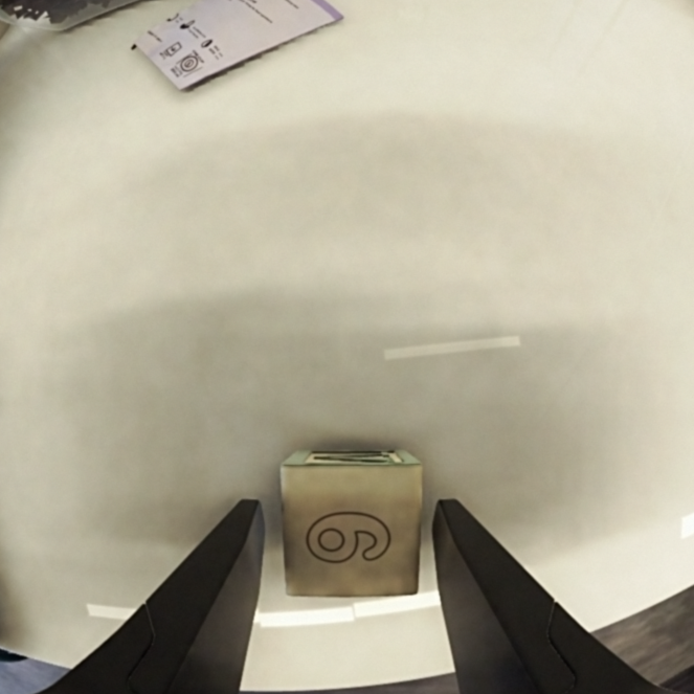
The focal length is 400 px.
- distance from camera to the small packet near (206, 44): 0.128 m.
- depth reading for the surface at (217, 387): 0.112 m.
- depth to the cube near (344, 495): 0.079 m.
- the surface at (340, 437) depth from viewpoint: 0.110 m.
